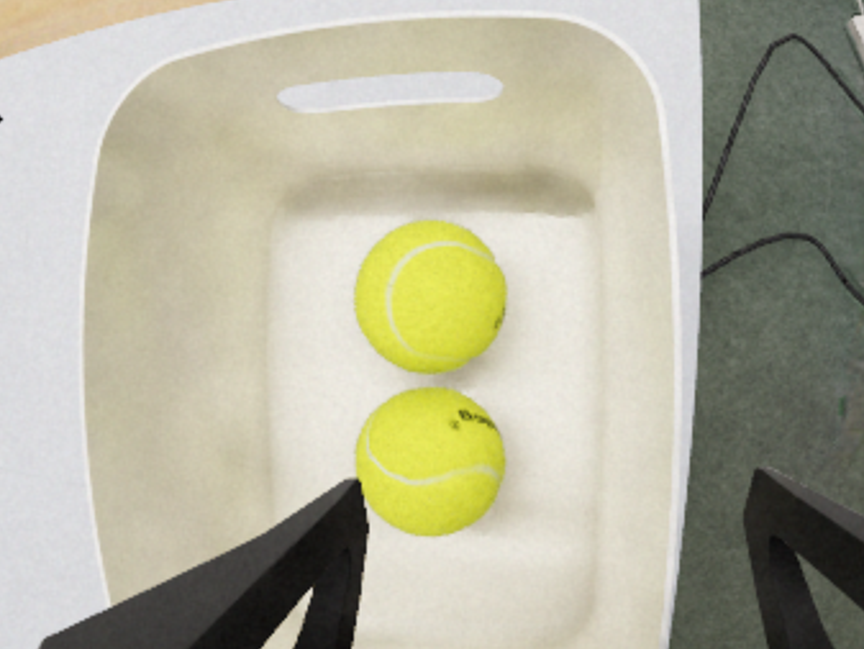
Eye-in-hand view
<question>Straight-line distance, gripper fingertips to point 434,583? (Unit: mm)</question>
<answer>209 mm</answer>
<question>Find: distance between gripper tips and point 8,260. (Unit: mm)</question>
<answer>416 mm</answer>
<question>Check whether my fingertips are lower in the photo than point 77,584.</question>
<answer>no</answer>
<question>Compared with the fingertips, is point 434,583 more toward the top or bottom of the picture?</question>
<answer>bottom</answer>
